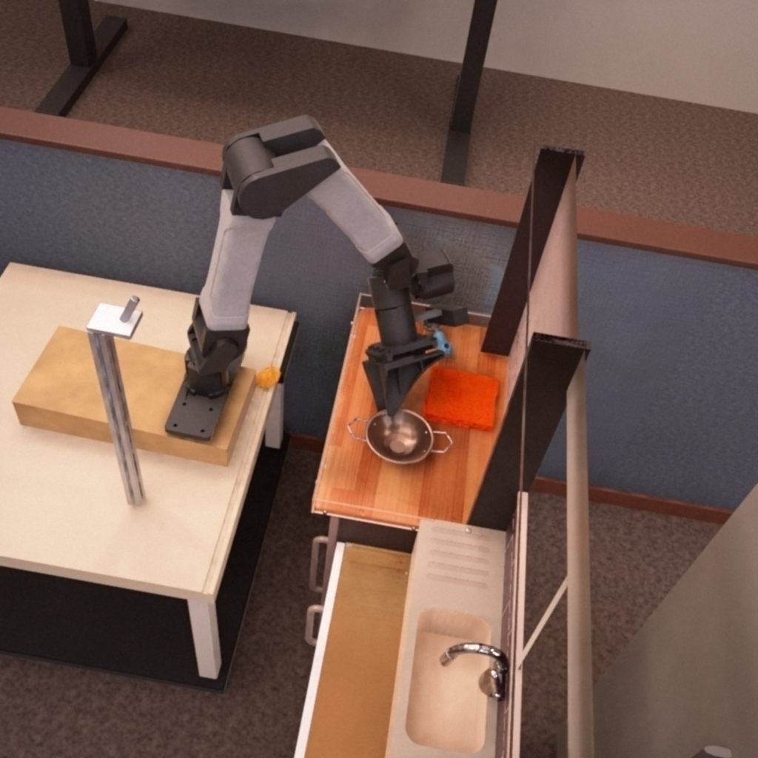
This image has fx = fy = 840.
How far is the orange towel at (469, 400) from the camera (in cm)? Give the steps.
Actual size ≈ 10.8 cm
Edge pixels: (427, 392), (495, 405)
Apparent size = √((495 − 427)² + (405 − 392)²) = 69 px
Depth = focal length × actual size / apparent size = 840 × 10.8 / 69 = 131.5 cm
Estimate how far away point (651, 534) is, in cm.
178.0
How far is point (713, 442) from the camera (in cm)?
162.6
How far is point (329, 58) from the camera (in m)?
2.879
